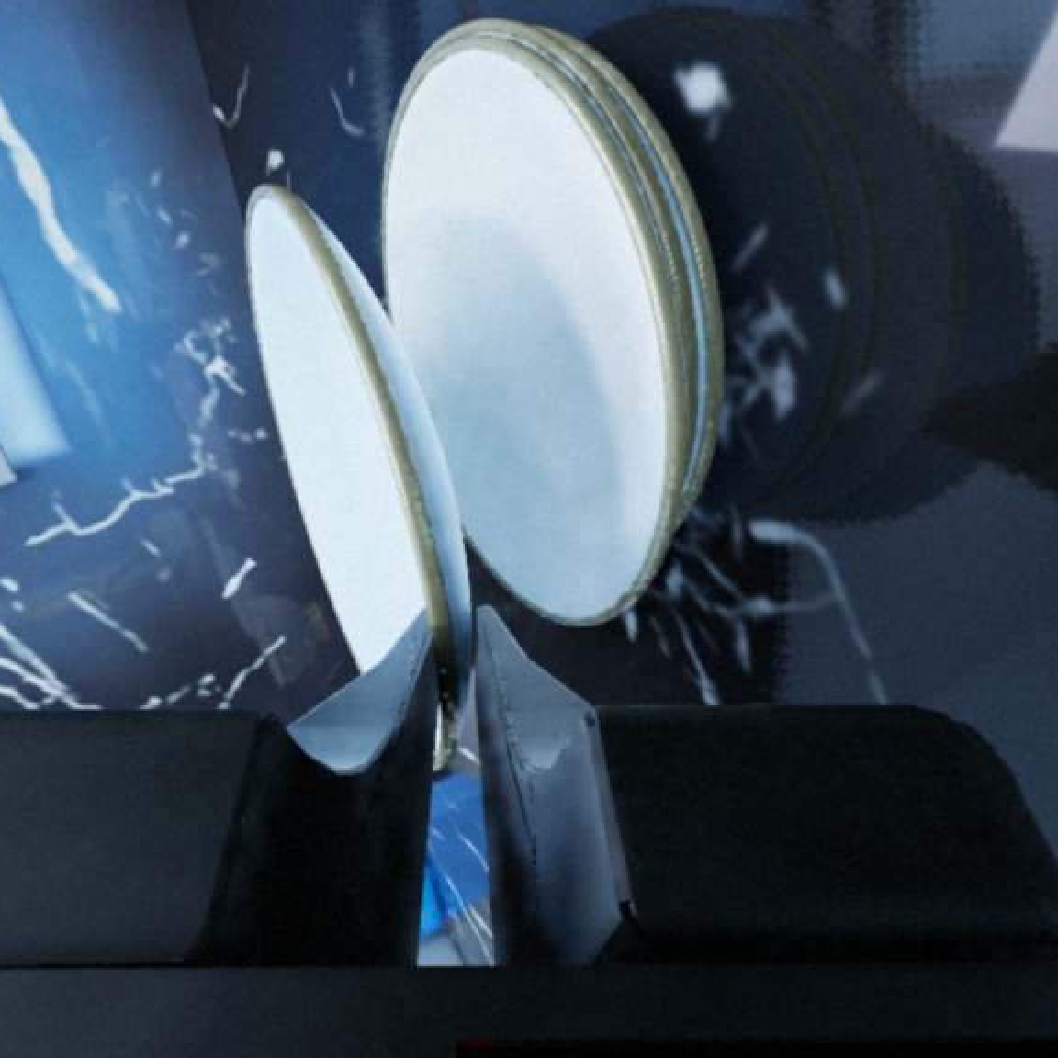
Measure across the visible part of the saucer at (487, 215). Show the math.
Physical size ≈ 13.2 cm
Edge pixels: (442, 46), (634, 602)
Size in the image = √((634 - 442)² + (602 - 46)²) = 588 px
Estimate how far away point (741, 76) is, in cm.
14.4
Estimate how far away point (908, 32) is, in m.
0.116
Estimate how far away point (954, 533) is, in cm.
13.9
